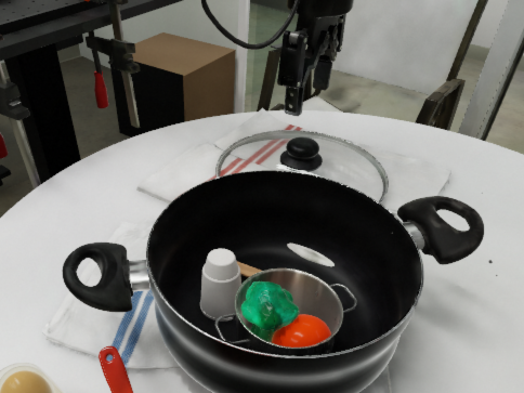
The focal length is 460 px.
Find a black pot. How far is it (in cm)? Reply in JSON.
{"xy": [387, 288], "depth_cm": 46.6}
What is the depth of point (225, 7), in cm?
198.5
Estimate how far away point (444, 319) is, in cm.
48.0
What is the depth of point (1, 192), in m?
1.871
